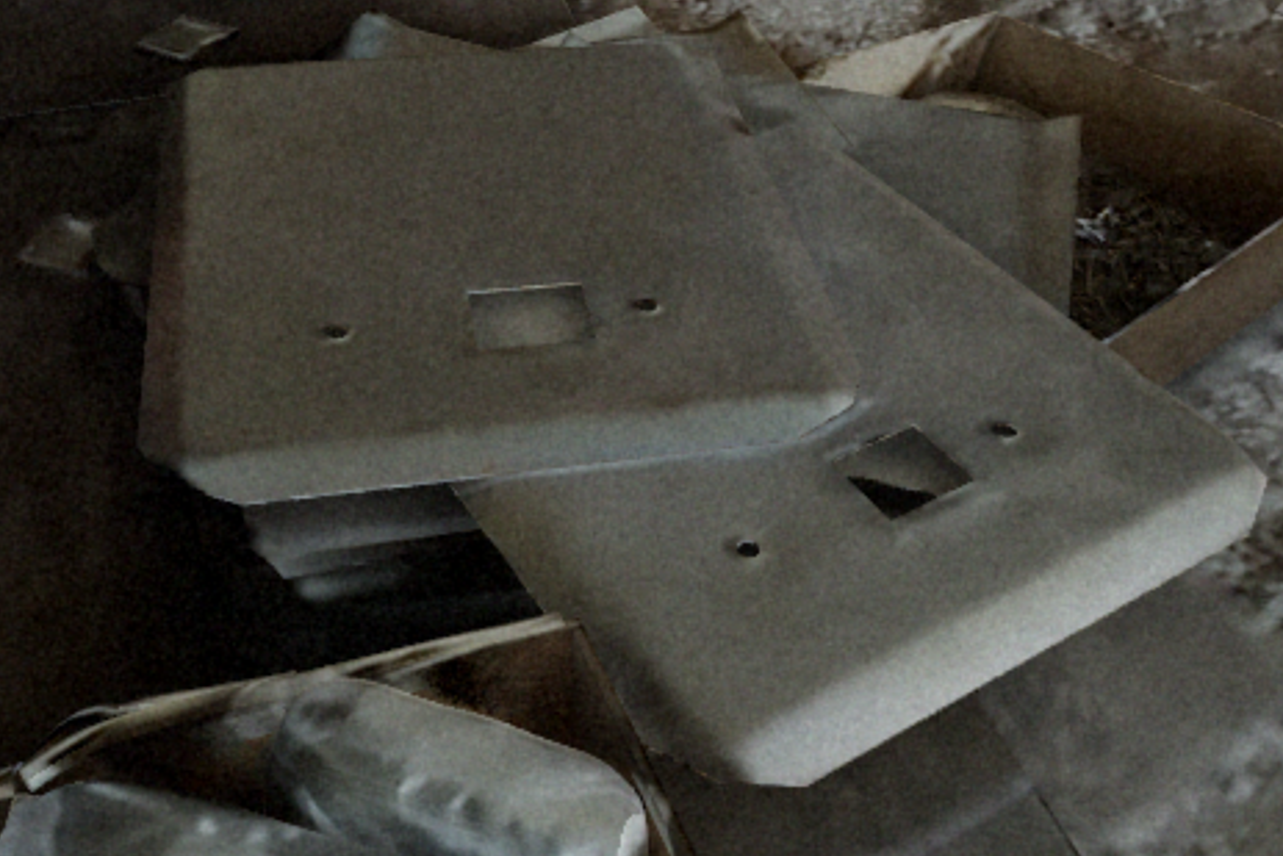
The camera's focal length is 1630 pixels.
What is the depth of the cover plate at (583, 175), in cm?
36.3
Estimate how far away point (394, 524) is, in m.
0.33
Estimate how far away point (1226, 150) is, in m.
0.52
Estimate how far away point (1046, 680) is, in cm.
37.3
